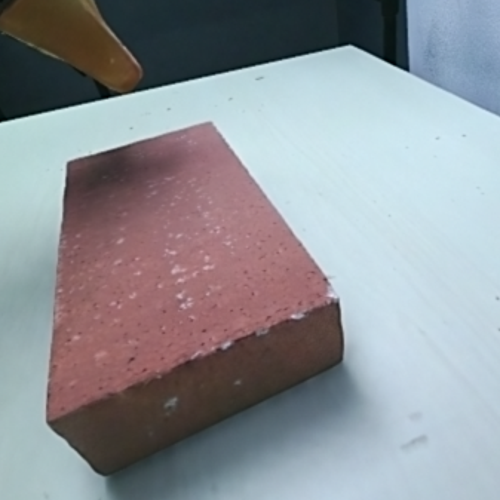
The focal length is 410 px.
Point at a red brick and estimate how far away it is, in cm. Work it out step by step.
Position in the image: (177, 303)
Edge pixels: (51, 336), (286, 223)
Apparent span = sqrt((286 - 51)**2 + (336 - 223)**2) = 261 px
True span ~ 11.9 cm
Distance from the camera = focal length * true span / apparent span = 410 * 11.9 / 261 = 18.7 cm
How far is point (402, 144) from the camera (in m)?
0.379
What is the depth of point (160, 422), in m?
0.169
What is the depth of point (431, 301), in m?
0.229
